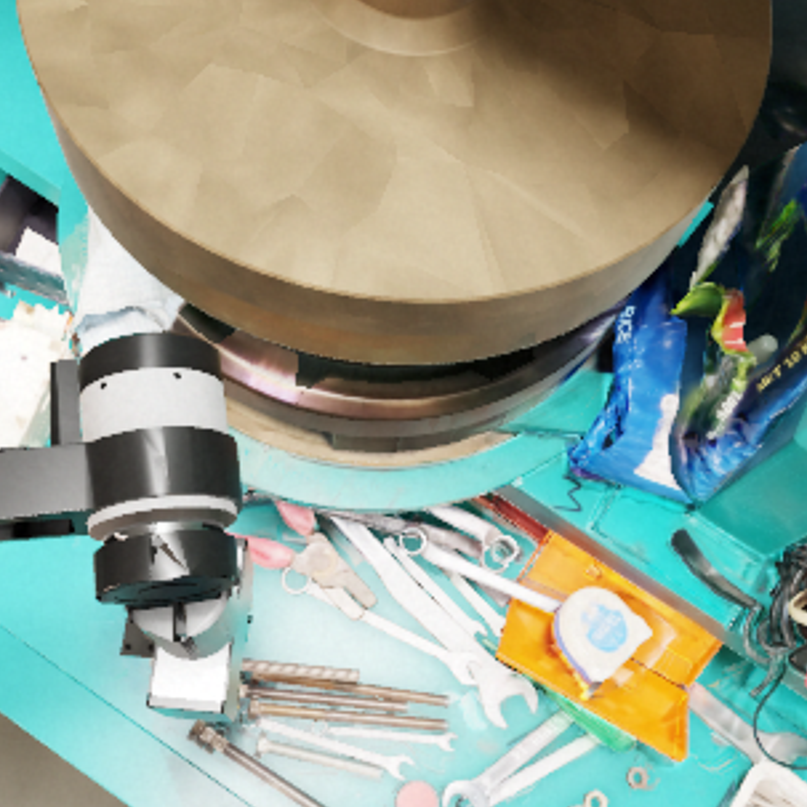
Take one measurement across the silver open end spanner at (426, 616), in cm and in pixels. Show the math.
True span ≈ 20.4 cm
Edges: (325, 515), (507, 697)
Span in pixels = √((507 - 325)² + (697 - 515)²) = 257 px
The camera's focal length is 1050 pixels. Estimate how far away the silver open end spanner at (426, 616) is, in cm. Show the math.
Depth = focal length · true span / span in pixels = 1050 · 20.4 / 257 = 83.3 cm
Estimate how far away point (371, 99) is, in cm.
53.7
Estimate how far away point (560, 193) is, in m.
0.529
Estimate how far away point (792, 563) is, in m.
0.733
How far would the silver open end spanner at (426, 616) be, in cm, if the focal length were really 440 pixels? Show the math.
Depth = focal length · true span / span in pixels = 440 · 20.4 / 257 = 34.9 cm
